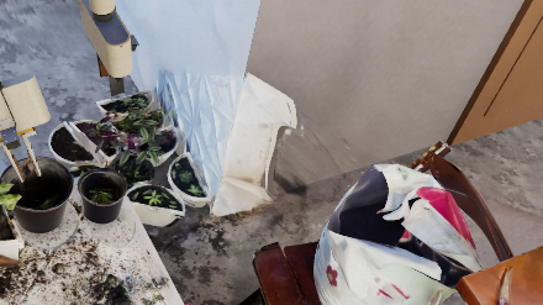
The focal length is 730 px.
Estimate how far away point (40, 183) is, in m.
1.549
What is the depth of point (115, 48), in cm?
124.3
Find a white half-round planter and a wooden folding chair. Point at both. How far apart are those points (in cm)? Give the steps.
White half-round planter: at (186, 182), depth ≈ 248.5 cm
Wooden folding chair: at (288, 303), depth ≈ 188.4 cm
Offset in the image plane ≈ 47.9 cm
Depth offset = 248.5 − 188.4 = 60.1 cm
Straight-line distance = √(offset in the image plane² + depth offset²) = √(47.9² + 60.1²) = 76.9 cm
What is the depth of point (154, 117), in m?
2.637
